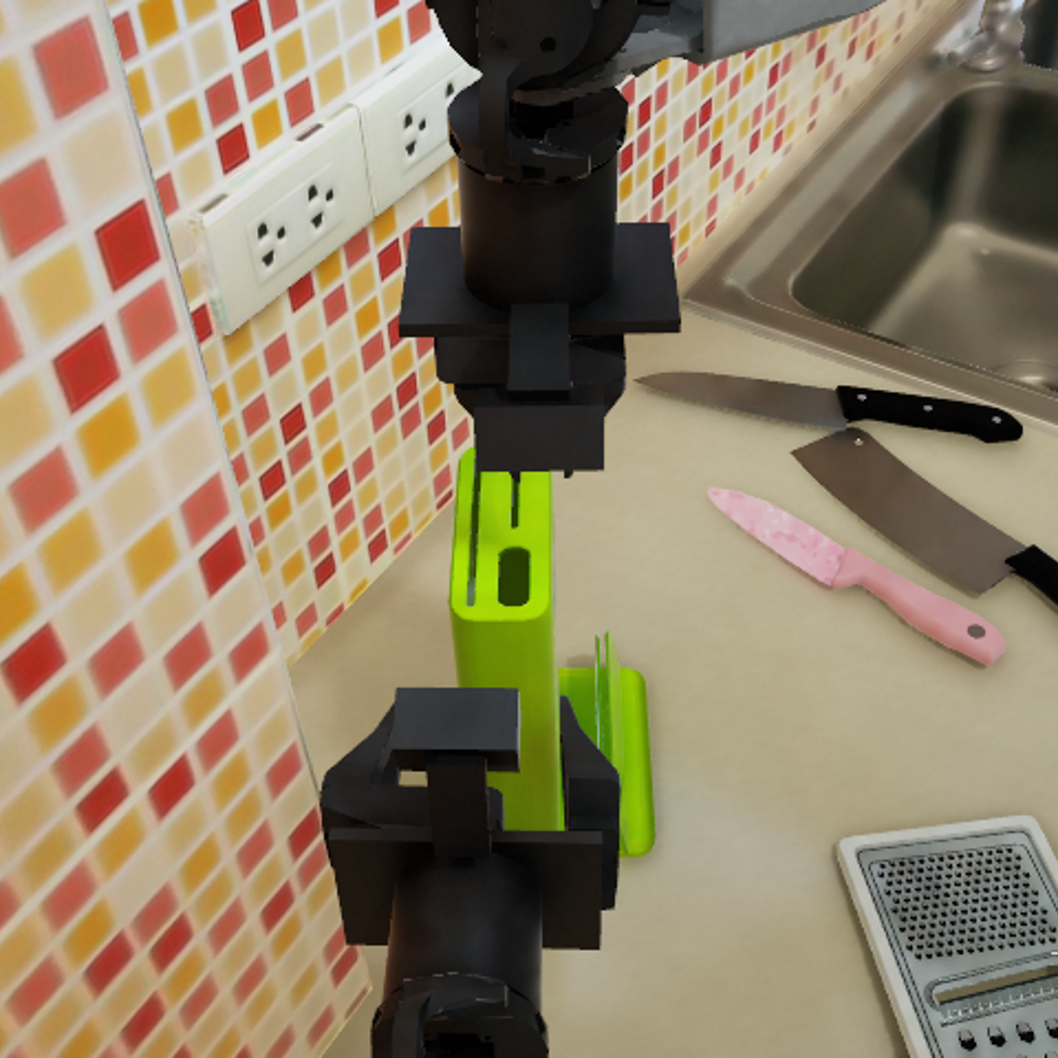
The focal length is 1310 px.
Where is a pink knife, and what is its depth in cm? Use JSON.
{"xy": [975, 631], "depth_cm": 80.8}
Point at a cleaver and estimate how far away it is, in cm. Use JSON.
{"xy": [931, 525], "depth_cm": 88.8}
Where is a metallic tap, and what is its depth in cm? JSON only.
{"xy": [1010, 60], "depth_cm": 131.3}
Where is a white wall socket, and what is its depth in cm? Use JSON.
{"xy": [232, 236], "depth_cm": 63.9}
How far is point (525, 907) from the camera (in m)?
0.48
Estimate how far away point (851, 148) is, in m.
1.23
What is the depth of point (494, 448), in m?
0.43
